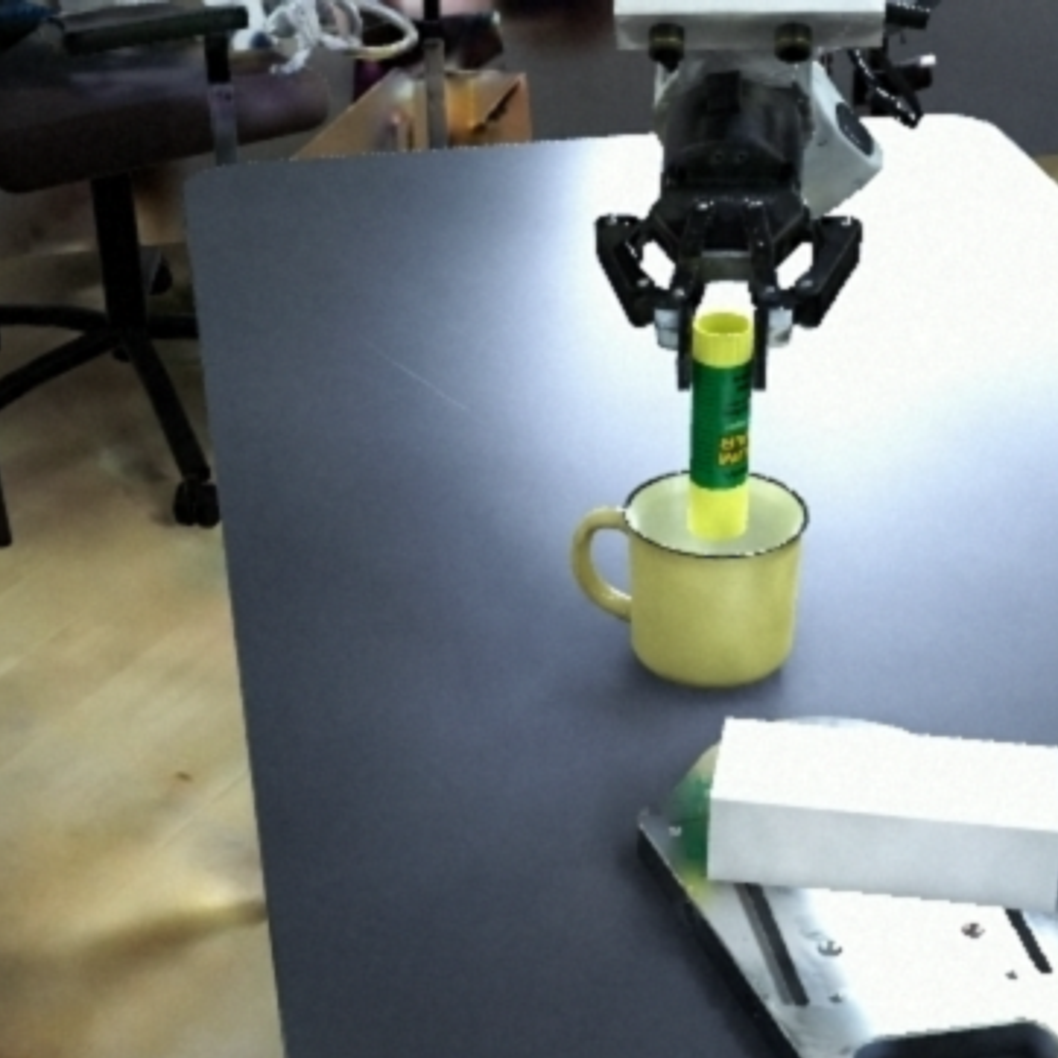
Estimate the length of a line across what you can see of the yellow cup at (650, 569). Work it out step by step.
Physical size ~ 12.5 cm
Edge pixels: (570, 558), (797, 589)
Apparent size = sqrt((797 - 570)**2 + (589 - 558)**2) = 229 px
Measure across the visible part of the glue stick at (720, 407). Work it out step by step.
Physical size ~ 8.8 cm
Edge pixels: (718, 490), (724, 313)
Apparent size = sqrt((724 - 718)**2 + (490 - 313)**2) = 177 px
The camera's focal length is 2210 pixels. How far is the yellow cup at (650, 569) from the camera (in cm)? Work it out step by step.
Depth = focal length * physical size / apparent size = 2210 * 12.5 / 229 = 120.6 cm
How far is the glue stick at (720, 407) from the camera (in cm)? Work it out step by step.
Depth = focal length * physical size / apparent size = 2210 * 8.8 / 177 = 109.9 cm
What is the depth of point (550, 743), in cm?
112.1
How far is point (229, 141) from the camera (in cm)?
257.2
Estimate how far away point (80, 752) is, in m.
2.413
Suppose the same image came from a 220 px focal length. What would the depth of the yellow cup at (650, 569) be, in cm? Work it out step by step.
Depth = focal length * physical size / apparent size = 220 * 12.5 / 229 = 12.0 cm
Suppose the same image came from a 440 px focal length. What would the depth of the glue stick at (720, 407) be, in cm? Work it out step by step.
Depth = focal length * physical size / apparent size = 440 * 8.8 / 177 = 21.9 cm
